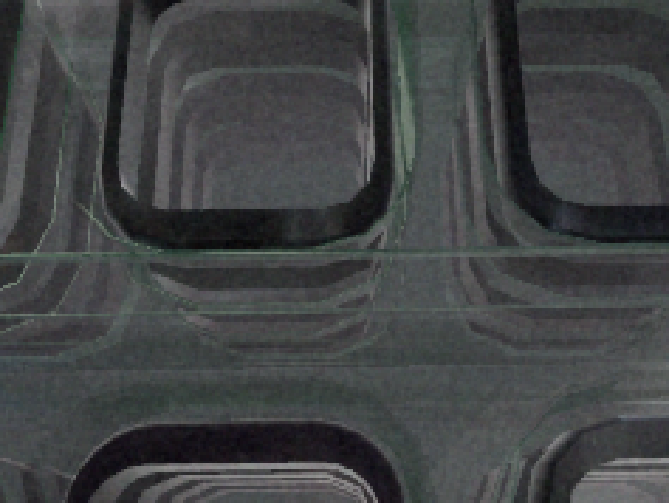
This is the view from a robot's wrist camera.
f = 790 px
**Question:** Between the spot at pixel (153, 9) and the spot at pixel (311, 447), which is further from where the shot was taken?
**Answer:** Between the spot at pixel (311, 447) and the spot at pixel (153, 9), the one lying at greater depth is the spot at pixel (153, 9).

**Question:** Between the spot at pixel (1, 4) and the spot at pixel (227, 439), which is further from where the shot was taken?
**Answer:** Between the spot at pixel (227, 439) and the spot at pixel (1, 4), the one lying at greater depth is the spot at pixel (1, 4).

**Question:** Camera distance of the spot at pixel (128, 162) (millimetres)?
**Answer:** Relative to the camera, the spot at pixel (128, 162) sits at a depth of 111 mm.

